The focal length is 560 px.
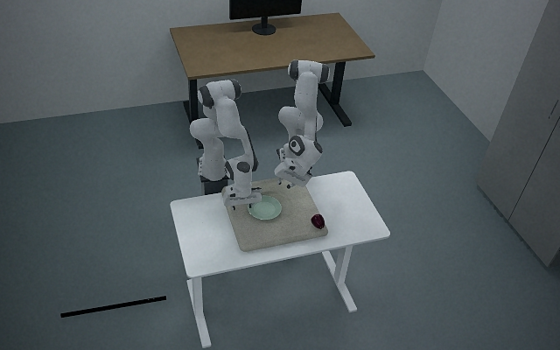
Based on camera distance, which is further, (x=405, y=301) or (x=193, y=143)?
(x=193, y=143)

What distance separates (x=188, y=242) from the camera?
2873 millimetres

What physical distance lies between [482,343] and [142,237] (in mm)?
2295

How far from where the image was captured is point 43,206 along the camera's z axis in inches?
156.27

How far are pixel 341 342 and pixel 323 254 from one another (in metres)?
0.662

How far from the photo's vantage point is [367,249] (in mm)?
3868

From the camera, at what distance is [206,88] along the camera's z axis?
2.699m

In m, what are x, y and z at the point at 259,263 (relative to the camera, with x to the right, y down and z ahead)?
(-0.104, 0.449, 2.810)

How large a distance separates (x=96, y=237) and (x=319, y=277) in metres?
1.536

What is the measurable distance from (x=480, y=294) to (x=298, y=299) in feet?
3.950

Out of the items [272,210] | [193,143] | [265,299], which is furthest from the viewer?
[193,143]

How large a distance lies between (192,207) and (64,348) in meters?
1.104

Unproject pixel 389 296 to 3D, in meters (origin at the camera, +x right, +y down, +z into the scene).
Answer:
(0.708, 0.782, 3.589)

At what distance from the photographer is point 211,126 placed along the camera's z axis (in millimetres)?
2991

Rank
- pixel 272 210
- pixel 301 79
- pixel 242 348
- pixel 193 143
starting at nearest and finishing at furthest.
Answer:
1. pixel 301 79
2. pixel 272 210
3. pixel 242 348
4. pixel 193 143

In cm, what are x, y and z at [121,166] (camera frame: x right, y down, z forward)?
(-123.6, -6.5, 433.0)

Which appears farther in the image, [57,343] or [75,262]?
[75,262]

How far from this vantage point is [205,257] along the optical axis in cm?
280.8

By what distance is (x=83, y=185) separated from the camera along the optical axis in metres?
4.153

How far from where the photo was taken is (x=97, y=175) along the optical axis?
4.240 m

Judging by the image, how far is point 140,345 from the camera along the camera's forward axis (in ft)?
10.550

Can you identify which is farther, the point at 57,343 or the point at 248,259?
the point at 57,343

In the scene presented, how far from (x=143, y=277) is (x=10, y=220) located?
108.3 cm
